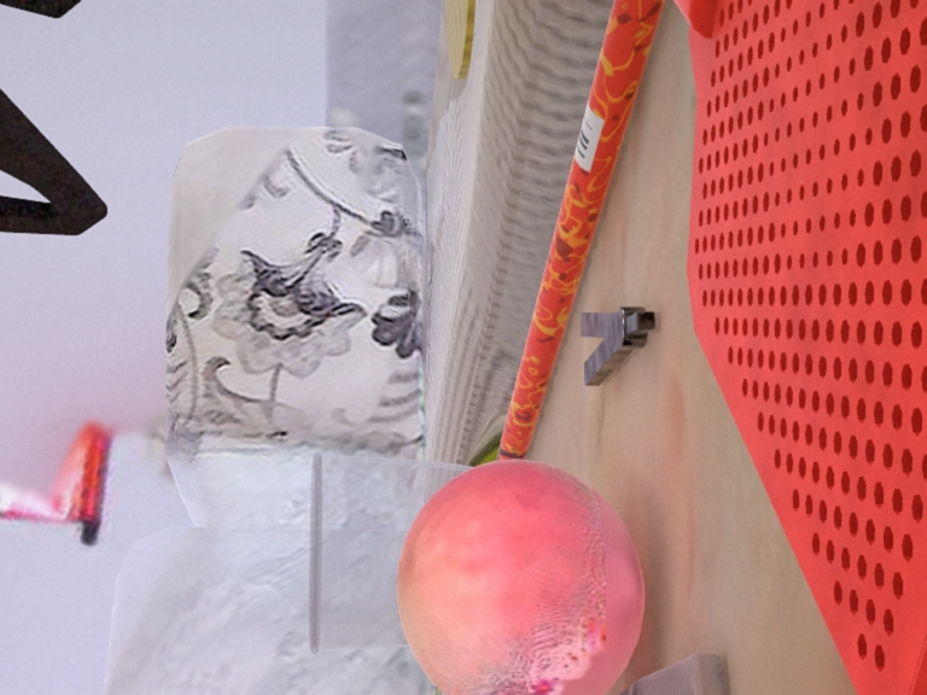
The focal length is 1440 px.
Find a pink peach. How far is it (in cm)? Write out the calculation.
Pixel: (505, 624)
Edge pixels: (397, 576), (643, 576)
Size in pixels = 643 - 397 = 246 px
Actual size ≈ 6.7 cm
Distance = focal length · actual size / size in pixels = 1440 · 6.7 / 246 = 39.2 cm
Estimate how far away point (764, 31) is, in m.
0.277
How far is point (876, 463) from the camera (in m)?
0.216
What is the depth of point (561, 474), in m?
0.402
